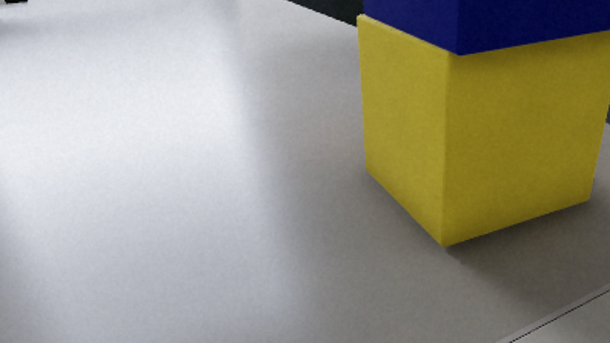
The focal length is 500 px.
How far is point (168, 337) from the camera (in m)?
0.128
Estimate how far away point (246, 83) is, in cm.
30.6
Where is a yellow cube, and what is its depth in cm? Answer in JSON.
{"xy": [481, 109], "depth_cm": 13.6}
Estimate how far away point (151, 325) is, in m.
0.132
